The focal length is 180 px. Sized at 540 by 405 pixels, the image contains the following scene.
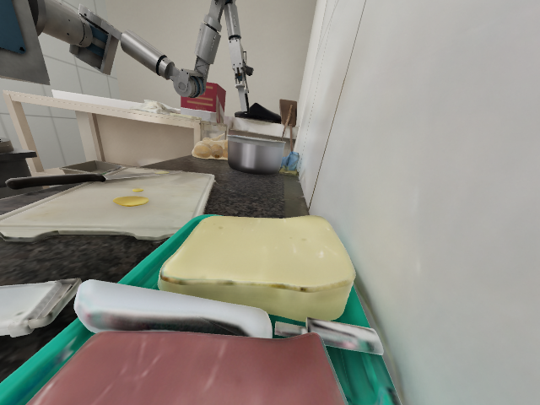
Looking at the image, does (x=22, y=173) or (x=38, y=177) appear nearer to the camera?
(x=38, y=177)

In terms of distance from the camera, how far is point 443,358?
0.280 ft

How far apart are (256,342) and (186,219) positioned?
0.268 m

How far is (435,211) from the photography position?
10.3 cm

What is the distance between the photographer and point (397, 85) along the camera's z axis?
16.4 centimetres

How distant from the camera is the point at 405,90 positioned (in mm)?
151

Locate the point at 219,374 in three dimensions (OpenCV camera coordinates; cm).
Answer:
(-2.0, 6.9, 7.1)

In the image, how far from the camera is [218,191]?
0.477m

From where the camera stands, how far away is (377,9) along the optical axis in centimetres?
24.3

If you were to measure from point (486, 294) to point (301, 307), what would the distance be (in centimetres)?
8.8

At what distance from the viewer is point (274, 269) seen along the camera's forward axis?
0.423 feet

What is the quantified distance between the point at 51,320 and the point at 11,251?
178 millimetres

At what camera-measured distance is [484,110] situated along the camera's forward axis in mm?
86

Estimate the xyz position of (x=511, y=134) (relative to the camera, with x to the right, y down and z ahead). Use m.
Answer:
(0.102, -0.029, 0.074)

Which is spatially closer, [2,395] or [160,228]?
[2,395]

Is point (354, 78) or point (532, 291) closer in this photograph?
point (532, 291)

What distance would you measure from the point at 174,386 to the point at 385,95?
265mm
